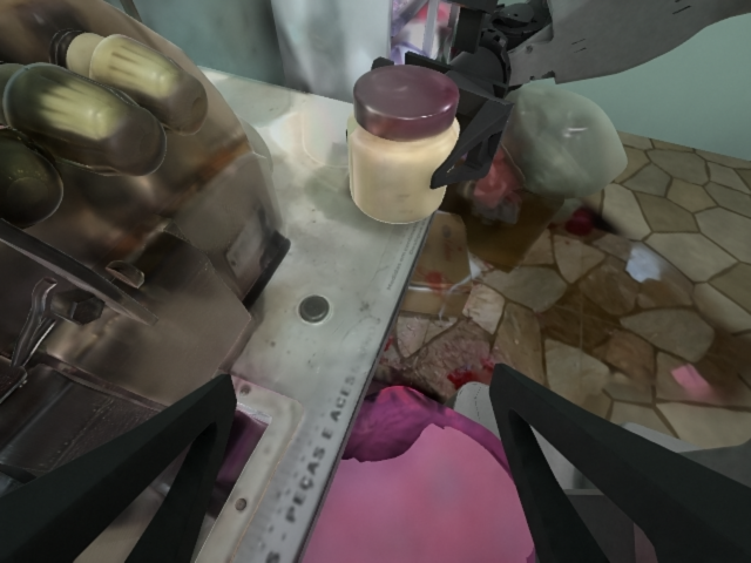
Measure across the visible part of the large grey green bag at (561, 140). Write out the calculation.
Physical span: about 40.5 cm
Endpoints: (529, 84), (592, 194)
Apparent span = sqrt((592 - 529)^2 + (194 - 84)^2) = 127 px
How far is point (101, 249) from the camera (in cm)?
15.5
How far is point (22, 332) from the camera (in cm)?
10.1
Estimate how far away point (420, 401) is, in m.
0.37
